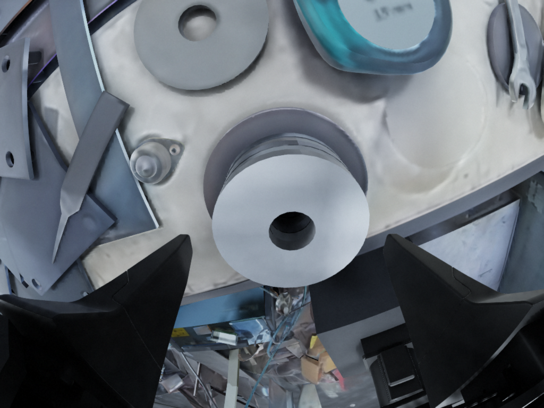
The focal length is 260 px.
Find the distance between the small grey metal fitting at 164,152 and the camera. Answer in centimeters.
14.4 centimetres
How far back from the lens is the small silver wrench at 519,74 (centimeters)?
10.5 centimetres
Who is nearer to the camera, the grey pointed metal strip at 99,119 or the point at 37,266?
the grey pointed metal strip at 99,119
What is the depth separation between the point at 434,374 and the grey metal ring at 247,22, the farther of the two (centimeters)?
4.5 centimetres
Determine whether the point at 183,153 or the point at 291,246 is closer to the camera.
the point at 291,246
